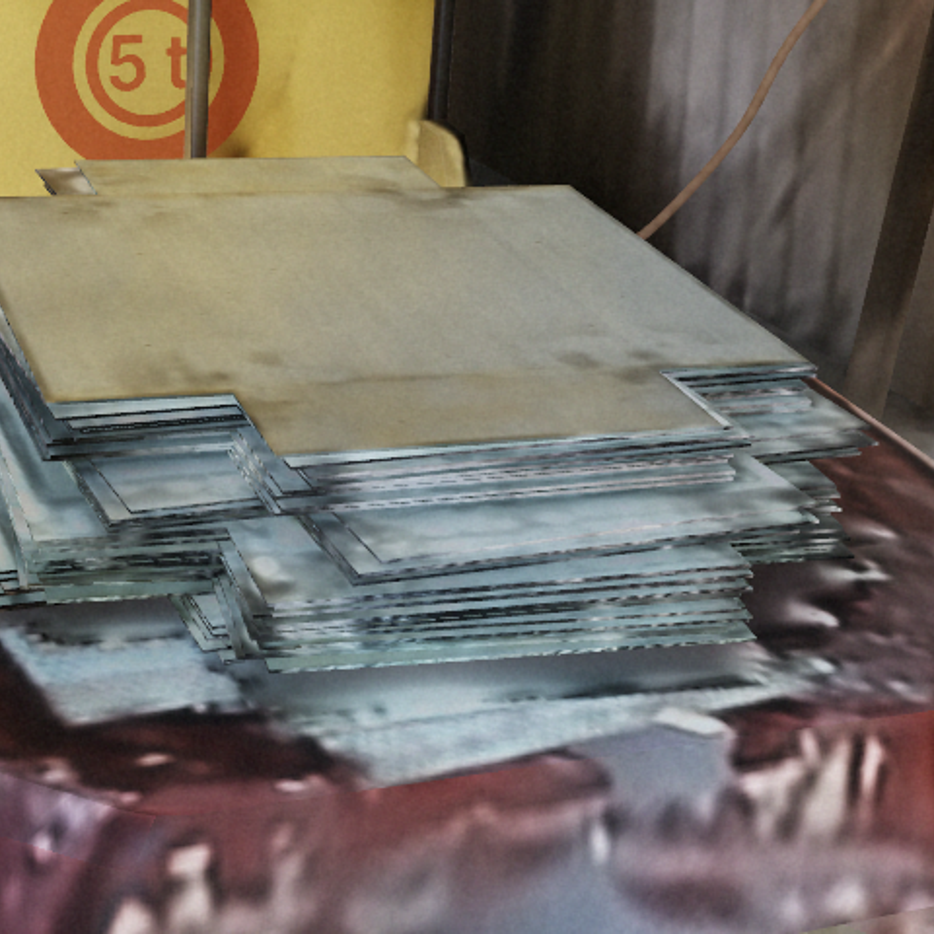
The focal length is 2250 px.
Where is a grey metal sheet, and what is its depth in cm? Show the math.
Pixel: (343, 339)
Endpoints: (2, 311), (725, 301)
Span in pixels = sqrt((725 - 2)^2 + (311 - 301)^2) = 723 px
Physical span: about 21.1 cm
Distance = focal length * physical span / span in pixels = 2250 * 21.1 / 723 = 65.7 cm
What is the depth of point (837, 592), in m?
0.61
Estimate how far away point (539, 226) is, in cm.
73.9
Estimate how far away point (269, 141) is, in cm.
186.0
